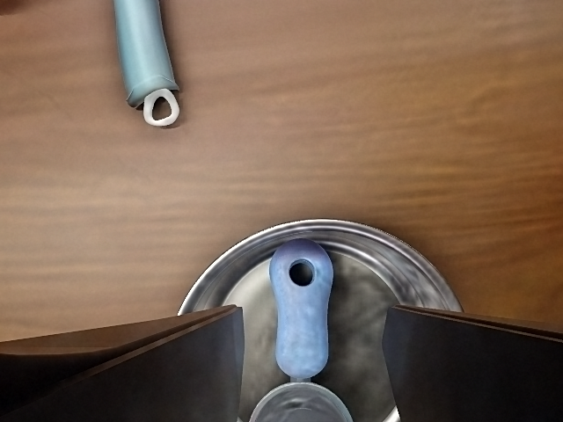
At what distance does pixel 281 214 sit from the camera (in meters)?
0.166

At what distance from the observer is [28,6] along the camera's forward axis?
170 millimetres

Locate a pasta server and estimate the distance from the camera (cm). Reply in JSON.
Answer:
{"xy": [142, 43], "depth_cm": 15.9}

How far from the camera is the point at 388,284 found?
164 millimetres

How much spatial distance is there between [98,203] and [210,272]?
6.0cm

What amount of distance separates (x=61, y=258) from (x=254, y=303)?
0.247 ft

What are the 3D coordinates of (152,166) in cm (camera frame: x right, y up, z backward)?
(-4.9, 1.7, -16.7)

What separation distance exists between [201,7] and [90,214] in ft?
0.296

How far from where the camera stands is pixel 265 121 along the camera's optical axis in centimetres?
16.8

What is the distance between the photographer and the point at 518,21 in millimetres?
169

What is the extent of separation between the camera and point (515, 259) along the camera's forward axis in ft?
0.542

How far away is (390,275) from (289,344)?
0.047 metres

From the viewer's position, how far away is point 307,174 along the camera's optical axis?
167 mm

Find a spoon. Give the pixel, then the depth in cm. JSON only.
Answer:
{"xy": [294, 405], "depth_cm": 15.8}

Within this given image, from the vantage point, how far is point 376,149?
0.167 metres

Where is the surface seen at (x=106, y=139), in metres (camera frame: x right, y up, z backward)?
(-0.067, 0.027, -0.168)
